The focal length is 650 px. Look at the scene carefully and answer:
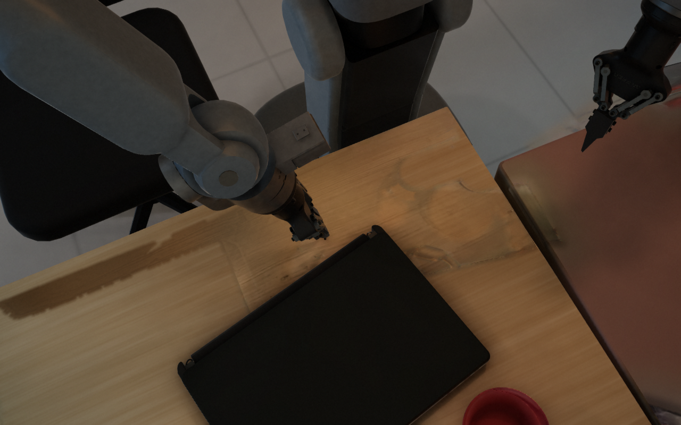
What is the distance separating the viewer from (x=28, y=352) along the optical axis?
899 mm

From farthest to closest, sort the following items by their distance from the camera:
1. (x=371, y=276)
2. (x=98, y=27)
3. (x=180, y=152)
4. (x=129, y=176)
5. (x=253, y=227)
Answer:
(x=129, y=176) > (x=253, y=227) > (x=371, y=276) > (x=180, y=152) > (x=98, y=27)

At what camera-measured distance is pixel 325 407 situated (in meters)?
0.822

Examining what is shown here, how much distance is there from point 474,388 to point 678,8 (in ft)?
1.650

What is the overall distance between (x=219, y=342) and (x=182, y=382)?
0.244 ft

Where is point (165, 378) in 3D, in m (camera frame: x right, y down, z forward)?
(-0.234, 0.222, 0.874)

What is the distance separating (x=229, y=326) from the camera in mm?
902

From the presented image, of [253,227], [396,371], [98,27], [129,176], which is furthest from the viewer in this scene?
[129,176]

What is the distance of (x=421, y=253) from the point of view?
0.937 m

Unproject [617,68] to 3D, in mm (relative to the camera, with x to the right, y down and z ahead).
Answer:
(322, -167, 759)

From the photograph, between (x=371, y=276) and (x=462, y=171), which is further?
(x=462, y=171)

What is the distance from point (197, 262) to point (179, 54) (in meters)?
0.677

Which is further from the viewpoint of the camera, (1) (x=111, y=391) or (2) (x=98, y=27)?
(1) (x=111, y=391)

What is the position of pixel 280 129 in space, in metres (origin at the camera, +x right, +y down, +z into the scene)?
(-0.065, -0.090, 0.707)

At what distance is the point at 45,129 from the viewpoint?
4.522 ft

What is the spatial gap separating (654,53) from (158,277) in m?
0.699

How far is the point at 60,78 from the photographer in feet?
1.672

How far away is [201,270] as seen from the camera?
0.941m

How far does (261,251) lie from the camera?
95.0cm

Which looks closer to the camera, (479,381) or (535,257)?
(479,381)

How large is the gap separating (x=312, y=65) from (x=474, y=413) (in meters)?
0.535

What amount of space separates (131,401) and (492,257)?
20.88 inches

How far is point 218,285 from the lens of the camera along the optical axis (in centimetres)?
93.0
